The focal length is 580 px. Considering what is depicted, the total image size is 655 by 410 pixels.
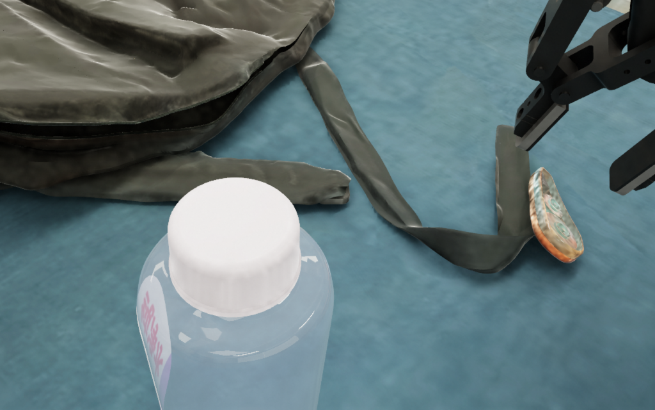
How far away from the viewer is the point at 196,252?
0.139 m

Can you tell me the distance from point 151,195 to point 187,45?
10.9 cm

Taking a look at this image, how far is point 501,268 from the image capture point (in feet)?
1.196

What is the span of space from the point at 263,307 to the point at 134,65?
12.41 inches

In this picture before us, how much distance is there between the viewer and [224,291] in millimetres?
141

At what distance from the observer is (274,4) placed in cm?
53.3

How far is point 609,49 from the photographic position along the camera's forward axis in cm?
26.5

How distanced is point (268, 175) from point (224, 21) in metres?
0.170

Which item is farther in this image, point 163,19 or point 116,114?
point 163,19

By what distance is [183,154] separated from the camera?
0.406m

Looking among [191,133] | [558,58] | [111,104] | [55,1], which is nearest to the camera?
[558,58]

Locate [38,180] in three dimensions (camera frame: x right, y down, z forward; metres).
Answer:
(-0.185, -0.016, 0.372)

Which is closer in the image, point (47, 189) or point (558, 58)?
point (558, 58)

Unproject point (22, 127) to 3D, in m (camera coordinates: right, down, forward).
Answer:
(-0.217, -0.055, 0.413)

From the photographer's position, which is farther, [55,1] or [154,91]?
[55,1]

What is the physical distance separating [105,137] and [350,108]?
19.1 centimetres

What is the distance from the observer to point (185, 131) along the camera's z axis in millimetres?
408

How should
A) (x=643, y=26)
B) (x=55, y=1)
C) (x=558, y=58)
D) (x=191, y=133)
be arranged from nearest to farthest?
1. (x=643, y=26)
2. (x=558, y=58)
3. (x=191, y=133)
4. (x=55, y=1)

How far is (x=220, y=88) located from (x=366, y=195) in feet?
0.414

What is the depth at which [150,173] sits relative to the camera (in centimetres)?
39.1

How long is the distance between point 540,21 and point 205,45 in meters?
0.240

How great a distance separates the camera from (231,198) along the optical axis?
152 millimetres

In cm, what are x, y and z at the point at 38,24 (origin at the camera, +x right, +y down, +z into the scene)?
(-21.6, -13.5, 43.4)
